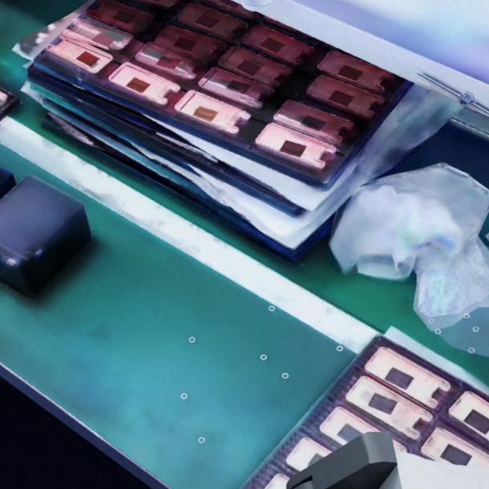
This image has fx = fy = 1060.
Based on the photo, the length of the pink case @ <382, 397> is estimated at 0.1m.
